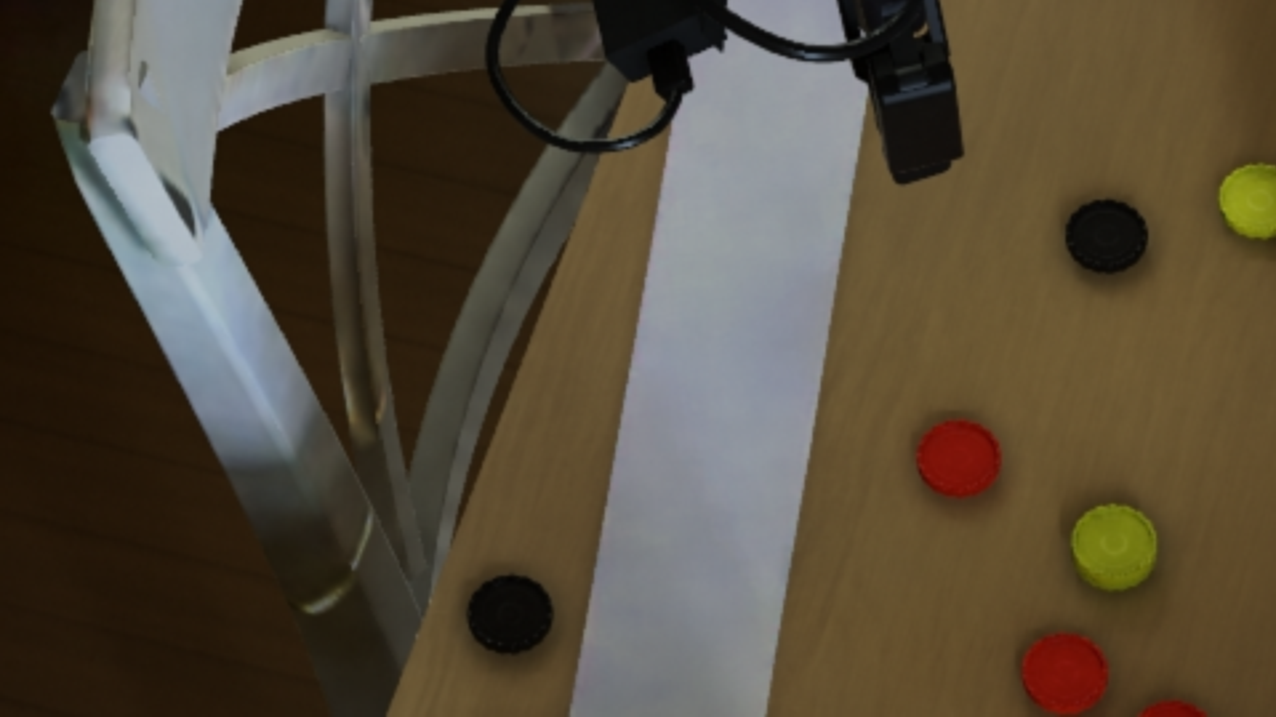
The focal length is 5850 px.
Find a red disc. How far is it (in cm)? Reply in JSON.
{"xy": [962, 459], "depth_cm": 222.0}
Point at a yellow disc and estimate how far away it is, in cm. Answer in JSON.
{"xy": [1258, 190], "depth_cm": 228.7}
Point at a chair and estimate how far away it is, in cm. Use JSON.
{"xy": [134, 67], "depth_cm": 212.1}
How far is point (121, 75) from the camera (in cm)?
211.4
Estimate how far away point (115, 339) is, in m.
3.142
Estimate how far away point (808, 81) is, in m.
2.323
